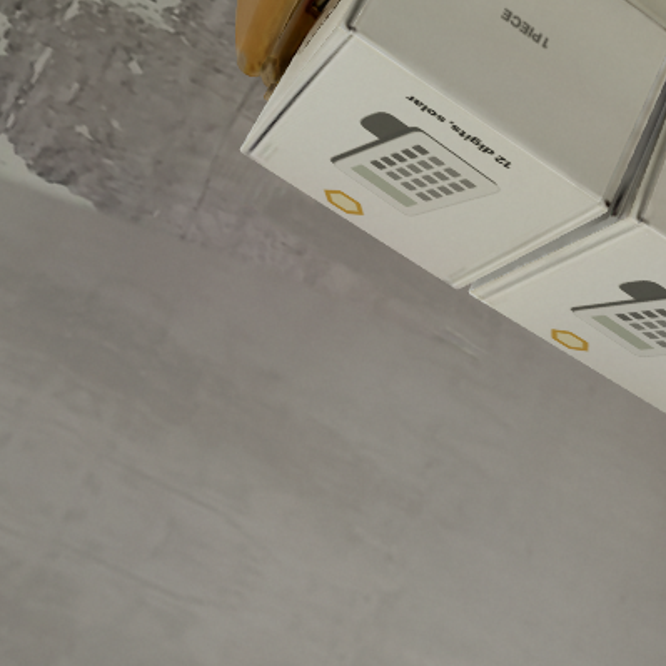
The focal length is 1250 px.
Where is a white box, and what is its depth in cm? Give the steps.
Location: (484, 77)
Edges: (327, 4), (617, 189)
Apparent span = √((617 - 327)² + (189 - 4)²) = 344 px
Physical span ≈ 14.2 cm
Distance = focal length · physical span / apparent span = 1250 · 14.2 / 344 = 51.6 cm
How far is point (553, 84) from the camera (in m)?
0.495
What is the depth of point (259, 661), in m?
0.780
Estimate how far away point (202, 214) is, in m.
0.831
